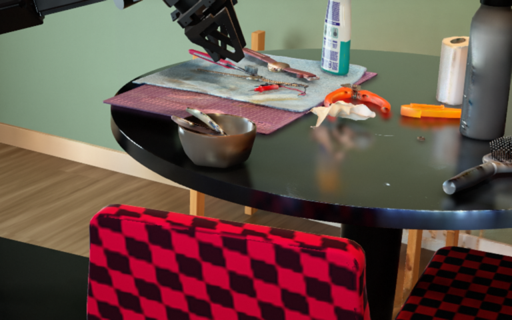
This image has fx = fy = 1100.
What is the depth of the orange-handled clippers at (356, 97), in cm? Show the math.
Physical size ≈ 9.6 cm
Opposite edges: (328, 94), (385, 100)
Apparent size = √((385 - 328)² + (100 - 94)²) = 57 px
Distance from the camera = focal length · physical size / apparent size = 1100 · 9.6 / 57 = 185.3 cm
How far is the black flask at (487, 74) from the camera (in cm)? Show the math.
Physical size ≈ 20.2 cm
Opposite edges: (481, 139), (495, 6)
Apparent size = √((495 - 481)² + (139 - 6)²) = 134 px
Distance from the camera = focal length · physical size / apparent size = 1100 · 20.2 / 134 = 165.8 cm
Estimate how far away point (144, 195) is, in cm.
350.2
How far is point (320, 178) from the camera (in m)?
1.486
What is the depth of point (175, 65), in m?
2.036
